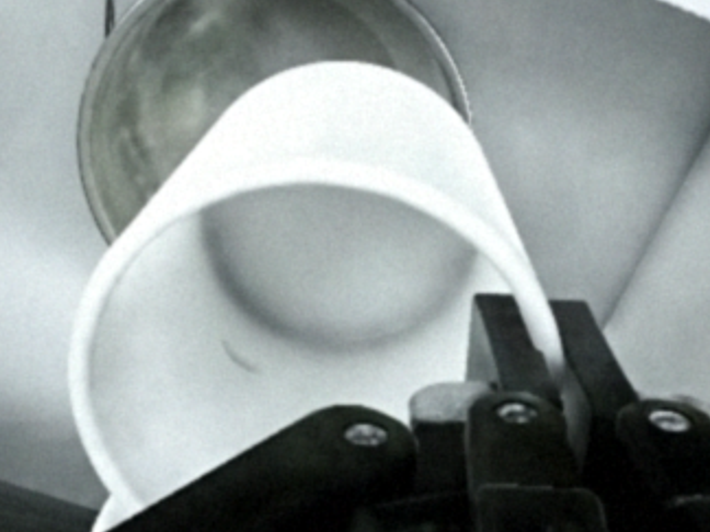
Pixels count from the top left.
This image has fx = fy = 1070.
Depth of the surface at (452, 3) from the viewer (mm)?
371
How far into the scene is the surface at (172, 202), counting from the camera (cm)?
14.3
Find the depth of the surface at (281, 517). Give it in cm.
10.6
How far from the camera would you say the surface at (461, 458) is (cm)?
12.7
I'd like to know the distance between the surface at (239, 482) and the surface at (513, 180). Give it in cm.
29.6
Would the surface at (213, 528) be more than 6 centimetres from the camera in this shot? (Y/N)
Y
